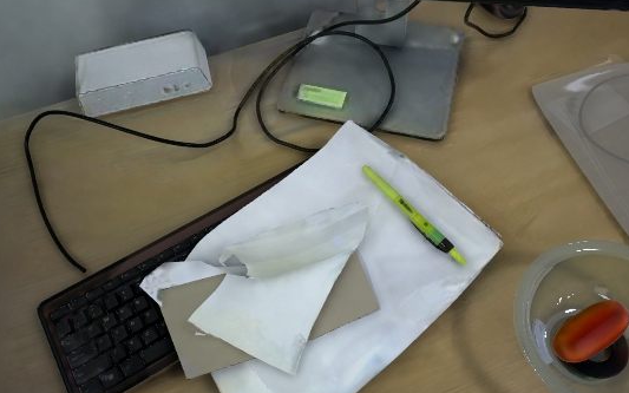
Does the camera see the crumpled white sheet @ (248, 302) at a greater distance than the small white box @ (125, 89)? no
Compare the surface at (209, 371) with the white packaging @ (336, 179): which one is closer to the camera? the surface at (209, 371)
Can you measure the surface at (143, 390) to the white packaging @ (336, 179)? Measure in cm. 31.7cm
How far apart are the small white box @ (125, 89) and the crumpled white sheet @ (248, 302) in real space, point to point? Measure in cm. 36.3cm
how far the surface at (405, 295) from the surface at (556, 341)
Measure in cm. 15.2cm
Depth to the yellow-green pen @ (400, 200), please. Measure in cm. 57.1cm
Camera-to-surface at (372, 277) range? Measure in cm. 55.5cm
